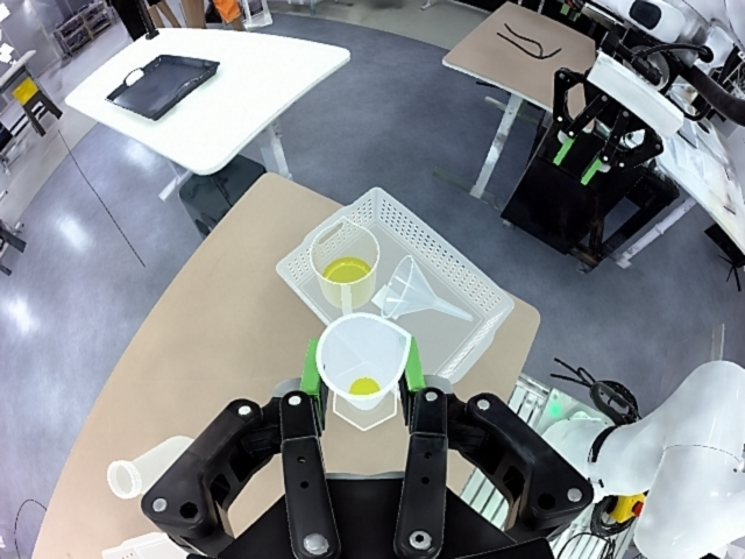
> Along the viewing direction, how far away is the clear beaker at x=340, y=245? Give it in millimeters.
490 mm
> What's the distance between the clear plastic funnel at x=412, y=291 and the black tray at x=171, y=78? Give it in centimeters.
107.5 cm
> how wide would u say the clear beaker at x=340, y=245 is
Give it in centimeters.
9.5 cm
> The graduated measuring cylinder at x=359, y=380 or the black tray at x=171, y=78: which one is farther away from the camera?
the black tray
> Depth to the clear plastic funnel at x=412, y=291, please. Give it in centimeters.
44.1 cm
